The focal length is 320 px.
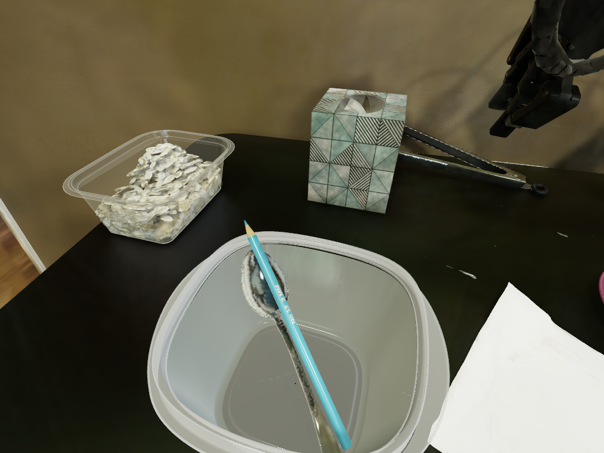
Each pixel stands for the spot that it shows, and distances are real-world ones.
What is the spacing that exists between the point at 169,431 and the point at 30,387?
0.118 m

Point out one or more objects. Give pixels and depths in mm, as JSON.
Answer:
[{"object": "metal spoon", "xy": [252, 268], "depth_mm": 261}, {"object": "patterned box", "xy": [341, 153], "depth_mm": 408}, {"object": "blue coloured pencil", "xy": [331, 409], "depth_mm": 218}]

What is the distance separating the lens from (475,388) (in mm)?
250

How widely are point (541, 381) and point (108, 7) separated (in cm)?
80.0

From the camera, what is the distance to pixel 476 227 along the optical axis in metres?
0.425

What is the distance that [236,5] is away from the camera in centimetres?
52.4

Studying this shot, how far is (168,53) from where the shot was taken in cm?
59.0

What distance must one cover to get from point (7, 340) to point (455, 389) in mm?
372

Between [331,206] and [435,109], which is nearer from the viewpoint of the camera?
[331,206]

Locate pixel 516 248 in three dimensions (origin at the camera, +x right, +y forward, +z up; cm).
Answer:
(26.4, 39.4, -2.7)

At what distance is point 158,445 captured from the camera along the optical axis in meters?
0.218

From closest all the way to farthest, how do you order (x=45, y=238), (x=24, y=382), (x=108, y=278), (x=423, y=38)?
1. (x=24, y=382)
2. (x=108, y=278)
3. (x=423, y=38)
4. (x=45, y=238)

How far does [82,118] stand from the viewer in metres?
0.711

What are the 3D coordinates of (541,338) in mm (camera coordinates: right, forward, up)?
(210, 282, -99)

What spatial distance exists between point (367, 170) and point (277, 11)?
0.319m

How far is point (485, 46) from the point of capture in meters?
0.492

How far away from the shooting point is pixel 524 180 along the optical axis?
1.629 feet

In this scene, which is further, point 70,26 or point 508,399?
point 70,26
